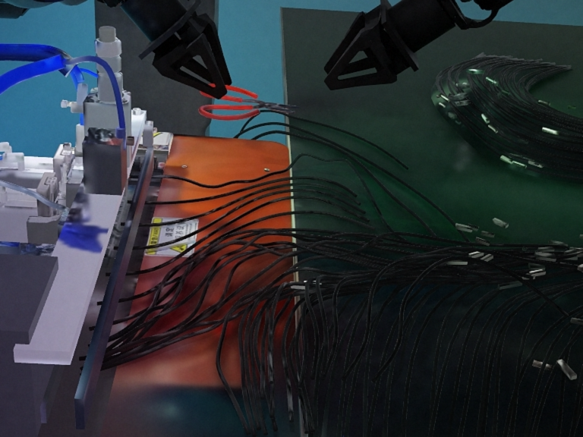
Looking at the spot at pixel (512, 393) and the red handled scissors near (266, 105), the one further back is the red handled scissors near (266, 105).
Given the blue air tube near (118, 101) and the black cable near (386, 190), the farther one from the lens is the black cable.
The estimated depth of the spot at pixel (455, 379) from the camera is 0.801 m.
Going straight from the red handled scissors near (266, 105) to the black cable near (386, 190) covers 0.174 m.
